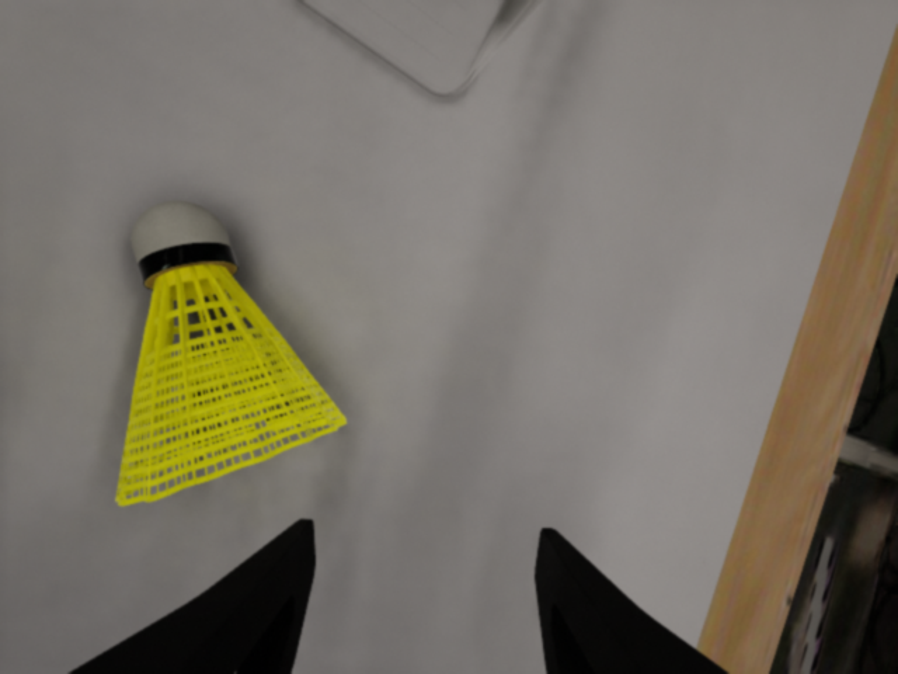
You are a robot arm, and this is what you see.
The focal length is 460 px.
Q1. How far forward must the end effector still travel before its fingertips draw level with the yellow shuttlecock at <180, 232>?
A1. 1.8 in

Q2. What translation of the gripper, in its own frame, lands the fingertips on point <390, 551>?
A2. Left by 0.7 in; down by 2.4 in; forward by 2.4 in

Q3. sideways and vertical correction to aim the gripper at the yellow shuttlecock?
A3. Left by 2.7 in; up by 2.5 in

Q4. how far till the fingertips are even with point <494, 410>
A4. 3.4 in

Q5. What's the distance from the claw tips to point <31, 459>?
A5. 5.1 in

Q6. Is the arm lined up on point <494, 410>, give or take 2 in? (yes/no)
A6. Yes

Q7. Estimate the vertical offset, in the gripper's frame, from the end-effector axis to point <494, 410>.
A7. Down by 0.5 in

